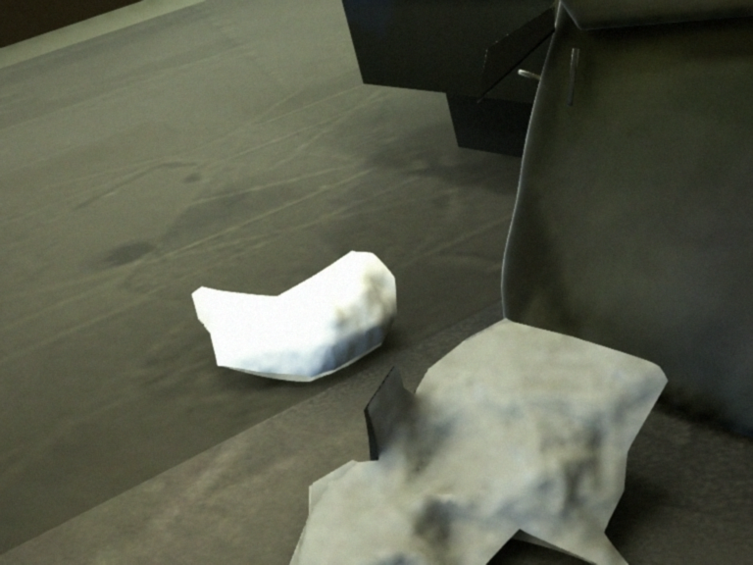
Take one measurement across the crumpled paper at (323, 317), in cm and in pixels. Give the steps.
Real size ≈ 13.7 cm
Edge pixels: (212, 344), (396, 300)
Size in pixels = √((396 - 212)² + (344 - 300)²) = 189 px
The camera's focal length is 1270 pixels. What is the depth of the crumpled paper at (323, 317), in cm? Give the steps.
Distance from the camera = focal length · real size / size in pixels = 1270 · 13.7 / 189 = 92.1 cm
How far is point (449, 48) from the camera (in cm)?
113.2
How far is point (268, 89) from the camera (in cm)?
187.4
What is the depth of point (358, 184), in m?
1.316
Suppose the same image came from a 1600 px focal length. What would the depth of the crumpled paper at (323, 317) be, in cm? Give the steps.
Distance from the camera = focal length · real size / size in pixels = 1600 · 13.7 / 189 = 116.0 cm
